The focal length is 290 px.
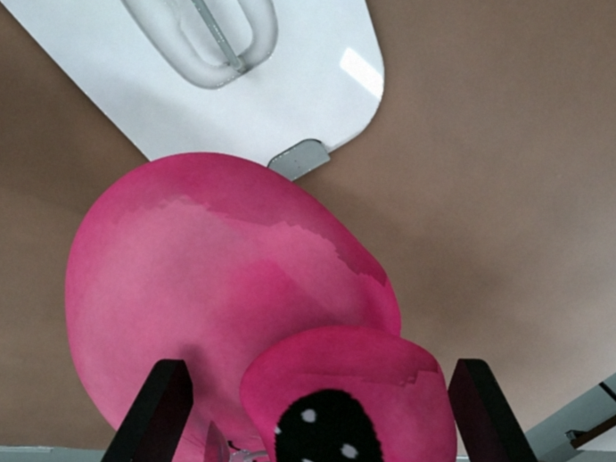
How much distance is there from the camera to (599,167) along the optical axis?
1.306ft

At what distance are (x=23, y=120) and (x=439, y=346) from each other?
679 millimetres

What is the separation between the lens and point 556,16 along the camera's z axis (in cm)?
28.3

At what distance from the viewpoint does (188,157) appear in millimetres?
135

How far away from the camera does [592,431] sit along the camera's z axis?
4.067ft

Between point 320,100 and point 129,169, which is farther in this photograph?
point 129,169

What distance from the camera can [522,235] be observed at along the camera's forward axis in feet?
1.464

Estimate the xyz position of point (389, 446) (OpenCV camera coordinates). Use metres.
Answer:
(0.020, 0.052, 0.070)

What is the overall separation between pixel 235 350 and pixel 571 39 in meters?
0.439

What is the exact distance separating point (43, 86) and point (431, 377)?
342mm

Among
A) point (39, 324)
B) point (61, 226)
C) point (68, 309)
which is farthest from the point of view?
point (39, 324)

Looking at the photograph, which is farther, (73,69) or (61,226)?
(61,226)

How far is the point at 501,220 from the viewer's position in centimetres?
42.2

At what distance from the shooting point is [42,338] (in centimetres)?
39.5

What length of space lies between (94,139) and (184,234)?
0.242 m

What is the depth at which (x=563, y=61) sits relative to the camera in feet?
1.012

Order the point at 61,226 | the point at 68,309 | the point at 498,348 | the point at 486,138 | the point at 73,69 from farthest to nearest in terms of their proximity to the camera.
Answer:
the point at 498,348
the point at 486,138
the point at 61,226
the point at 73,69
the point at 68,309

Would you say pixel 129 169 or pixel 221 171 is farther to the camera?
pixel 129 169

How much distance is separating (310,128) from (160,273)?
226 mm

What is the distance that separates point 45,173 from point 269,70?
0.230 metres

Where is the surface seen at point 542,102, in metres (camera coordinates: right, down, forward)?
(0.278, -0.152, 0.330)

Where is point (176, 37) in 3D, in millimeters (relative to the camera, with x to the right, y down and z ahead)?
(-105, -157, 246)

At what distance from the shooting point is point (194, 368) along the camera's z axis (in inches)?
3.96
